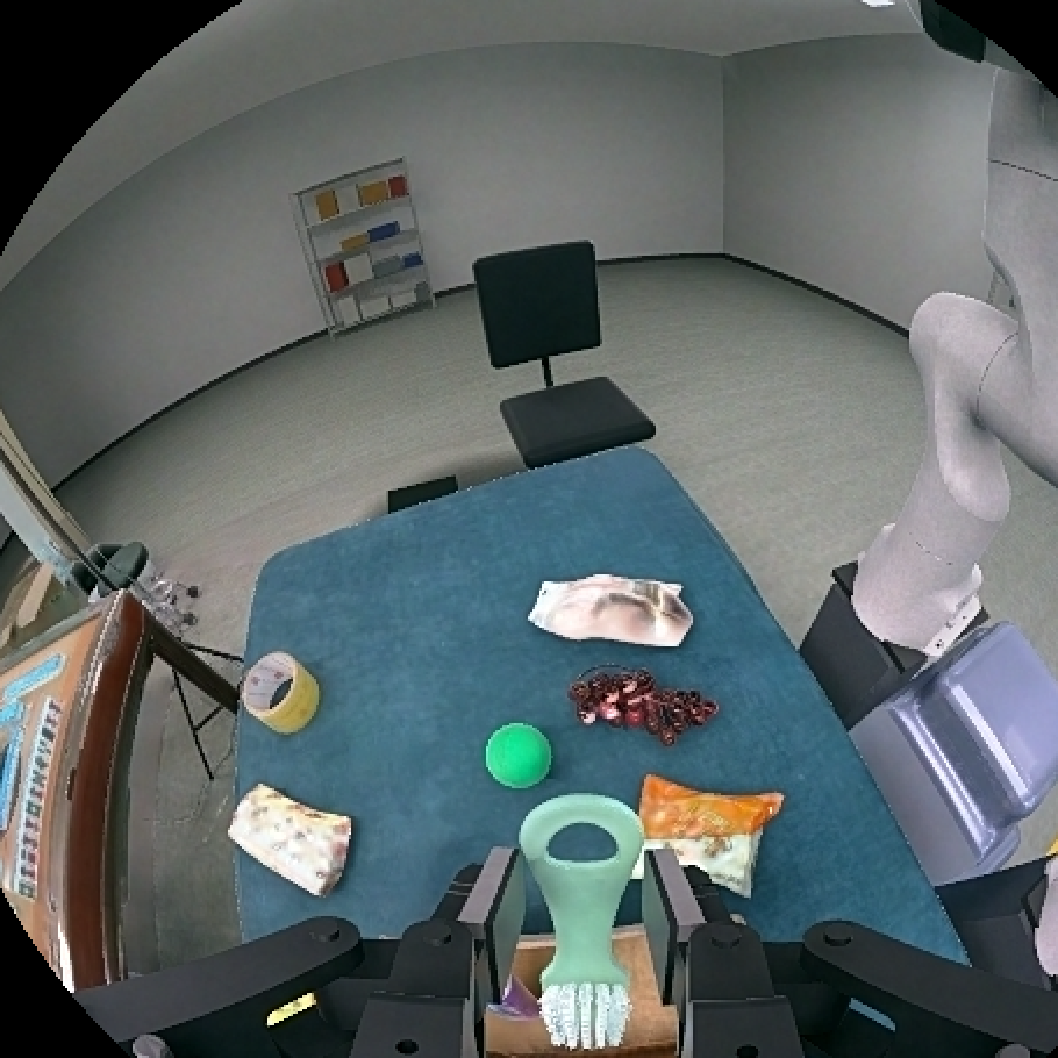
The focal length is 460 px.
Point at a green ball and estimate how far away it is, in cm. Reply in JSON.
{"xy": [524, 752], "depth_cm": 38.8}
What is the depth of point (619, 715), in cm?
44.9
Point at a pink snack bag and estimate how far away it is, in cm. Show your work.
Location: (608, 619)
Edge pixels: (537, 602), (690, 615)
Span in the image = √((690 - 537)² + (615 - 602)²) = 154 px
Physical span ≈ 18.0 cm
Distance from the camera = focal length × physical span / span in the image = 460 × 18.0 / 154 = 53.8 cm
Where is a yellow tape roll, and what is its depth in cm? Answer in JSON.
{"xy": [294, 705], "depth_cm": 44.9}
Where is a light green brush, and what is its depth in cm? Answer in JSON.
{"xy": [591, 970], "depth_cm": 11.8}
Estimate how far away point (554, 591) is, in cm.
55.3
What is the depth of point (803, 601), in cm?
144.1
